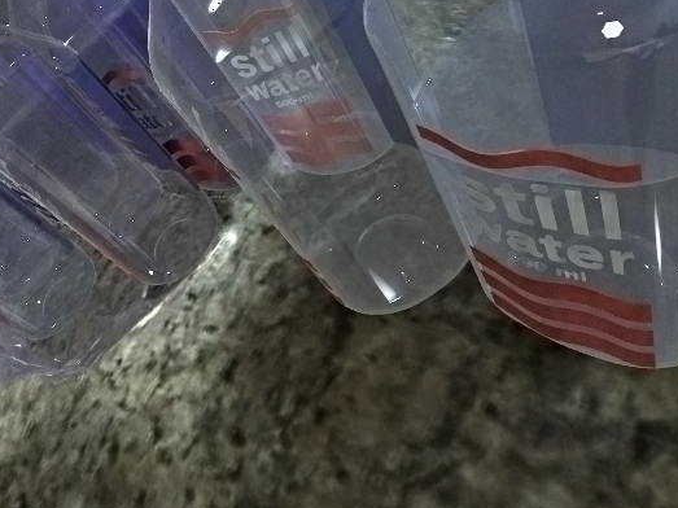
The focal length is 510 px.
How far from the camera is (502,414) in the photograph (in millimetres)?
186

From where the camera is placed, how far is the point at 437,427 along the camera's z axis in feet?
0.623

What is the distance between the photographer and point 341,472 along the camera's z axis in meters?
0.193

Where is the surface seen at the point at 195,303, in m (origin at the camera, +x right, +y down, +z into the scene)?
(-0.078, 0.024, 0.259)

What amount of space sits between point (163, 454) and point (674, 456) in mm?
173

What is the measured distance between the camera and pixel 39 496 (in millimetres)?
232

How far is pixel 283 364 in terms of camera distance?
0.730 feet

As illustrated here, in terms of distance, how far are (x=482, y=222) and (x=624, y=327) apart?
0.141 feet

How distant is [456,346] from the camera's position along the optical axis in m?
0.202

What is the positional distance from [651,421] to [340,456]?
0.091m

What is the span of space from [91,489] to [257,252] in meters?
0.131

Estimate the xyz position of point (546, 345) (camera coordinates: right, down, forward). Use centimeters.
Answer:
(6.2, 2.7, 19.2)

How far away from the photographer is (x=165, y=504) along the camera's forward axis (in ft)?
0.684

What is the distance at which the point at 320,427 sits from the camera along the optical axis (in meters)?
0.203
